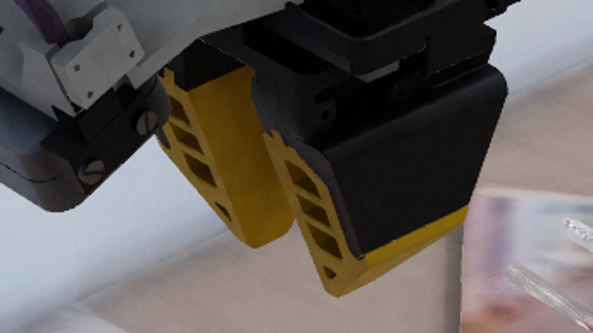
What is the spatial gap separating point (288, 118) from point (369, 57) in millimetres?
33

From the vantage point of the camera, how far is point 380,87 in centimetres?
100.4

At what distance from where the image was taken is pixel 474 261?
1.377 meters

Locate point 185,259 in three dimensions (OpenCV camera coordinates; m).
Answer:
(-0.037, 0.031, 1.393)

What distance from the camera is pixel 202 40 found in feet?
3.297

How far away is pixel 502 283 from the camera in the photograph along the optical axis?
1.364 meters

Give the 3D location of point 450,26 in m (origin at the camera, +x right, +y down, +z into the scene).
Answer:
(0.037, -0.033, 0.982)

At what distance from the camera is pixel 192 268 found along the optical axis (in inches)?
54.63

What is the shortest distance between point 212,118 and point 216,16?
2.91 inches

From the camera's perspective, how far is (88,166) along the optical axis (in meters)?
0.953

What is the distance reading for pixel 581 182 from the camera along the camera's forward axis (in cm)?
145.2

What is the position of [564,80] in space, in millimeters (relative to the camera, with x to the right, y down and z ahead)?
(99, -32, 1525)

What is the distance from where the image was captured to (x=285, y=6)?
977 mm

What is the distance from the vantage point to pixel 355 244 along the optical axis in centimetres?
101.1
